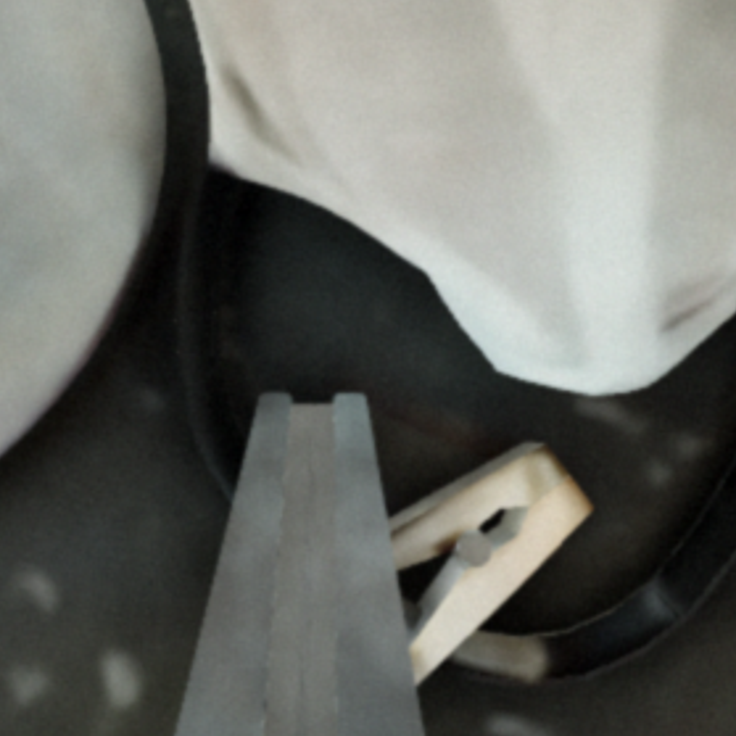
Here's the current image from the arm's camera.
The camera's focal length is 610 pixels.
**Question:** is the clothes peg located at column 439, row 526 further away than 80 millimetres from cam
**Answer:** Yes

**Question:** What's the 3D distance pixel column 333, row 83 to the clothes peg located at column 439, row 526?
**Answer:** Roughly 68 millimetres

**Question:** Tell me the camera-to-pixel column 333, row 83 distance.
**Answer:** Roughly 53 millimetres

